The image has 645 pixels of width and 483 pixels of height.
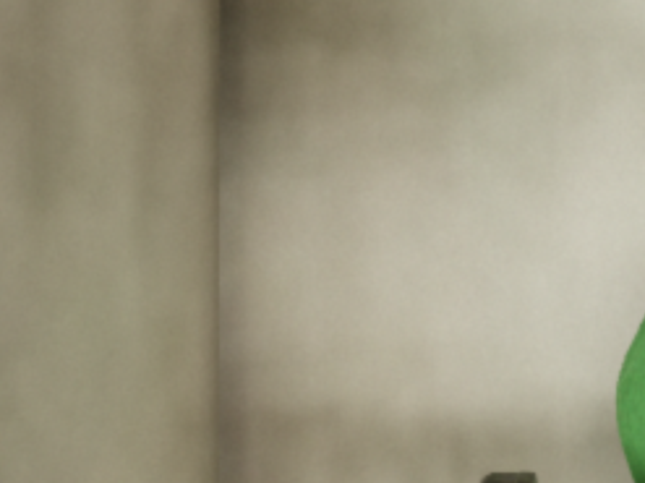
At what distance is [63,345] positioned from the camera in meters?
0.145

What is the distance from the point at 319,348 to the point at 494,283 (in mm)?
27

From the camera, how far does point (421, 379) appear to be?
19.8 cm

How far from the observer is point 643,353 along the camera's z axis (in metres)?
0.159

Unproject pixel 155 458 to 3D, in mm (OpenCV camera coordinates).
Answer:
(-21, 27, 178)

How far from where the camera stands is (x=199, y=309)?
19.2cm

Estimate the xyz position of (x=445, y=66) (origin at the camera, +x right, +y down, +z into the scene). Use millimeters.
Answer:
(16, -23, 186)

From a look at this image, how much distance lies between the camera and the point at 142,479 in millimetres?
173

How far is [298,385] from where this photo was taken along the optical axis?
0.664 ft

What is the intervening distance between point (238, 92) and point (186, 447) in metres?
0.049

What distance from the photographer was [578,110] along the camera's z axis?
0.602ft

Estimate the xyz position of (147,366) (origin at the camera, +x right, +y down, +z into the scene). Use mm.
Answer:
(-21, 15, 172)

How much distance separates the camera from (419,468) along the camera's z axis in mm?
202

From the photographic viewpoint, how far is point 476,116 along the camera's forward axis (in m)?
0.187
